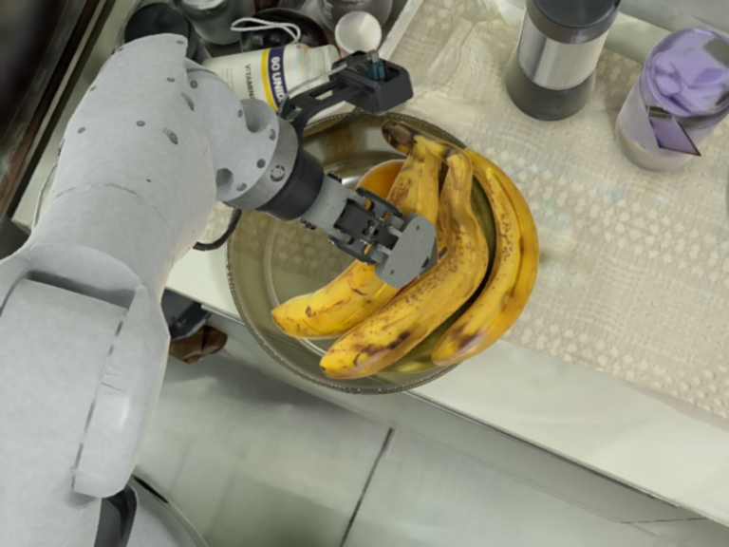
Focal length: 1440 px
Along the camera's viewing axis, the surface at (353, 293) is 1.2 metres out.
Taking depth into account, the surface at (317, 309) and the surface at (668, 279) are 0.3 metres apart.
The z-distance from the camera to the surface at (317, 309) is 1.2 metres.
